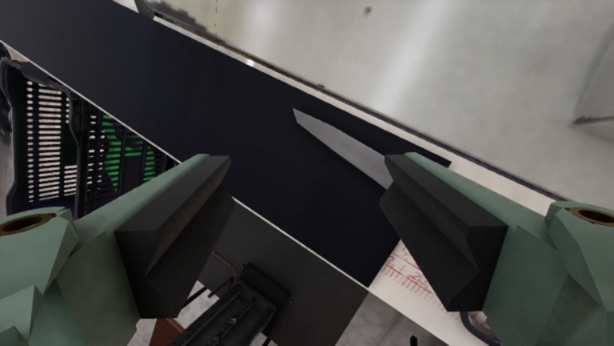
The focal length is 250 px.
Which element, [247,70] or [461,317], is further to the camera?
[247,70]

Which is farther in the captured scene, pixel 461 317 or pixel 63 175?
pixel 63 175

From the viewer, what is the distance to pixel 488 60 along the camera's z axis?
0.137 metres

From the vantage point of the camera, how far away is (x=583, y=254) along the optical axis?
0.030 m

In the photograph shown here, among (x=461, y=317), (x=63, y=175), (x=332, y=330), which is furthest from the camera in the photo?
(x=63, y=175)

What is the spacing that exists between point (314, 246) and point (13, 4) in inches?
18.48

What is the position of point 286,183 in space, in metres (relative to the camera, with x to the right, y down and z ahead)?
(-0.016, 0.009, 0.197)

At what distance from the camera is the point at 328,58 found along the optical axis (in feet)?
0.559

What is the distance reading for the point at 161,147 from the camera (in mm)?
245

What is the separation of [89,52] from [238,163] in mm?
219

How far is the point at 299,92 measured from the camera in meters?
0.181

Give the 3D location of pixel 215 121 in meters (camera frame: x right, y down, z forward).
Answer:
(-0.080, -0.045, 0.215)

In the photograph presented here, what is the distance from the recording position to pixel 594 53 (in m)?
0.121

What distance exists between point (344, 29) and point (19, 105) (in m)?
1.126

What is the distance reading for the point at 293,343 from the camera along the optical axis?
2.535ft

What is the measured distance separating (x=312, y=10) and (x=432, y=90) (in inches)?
3.82

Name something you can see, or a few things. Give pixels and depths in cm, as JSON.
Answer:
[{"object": "black handled scissors", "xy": [336, 138], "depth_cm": 17.1}, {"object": "black plastic basket", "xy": [82, 109], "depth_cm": 63.7}]

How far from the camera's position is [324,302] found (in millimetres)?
705
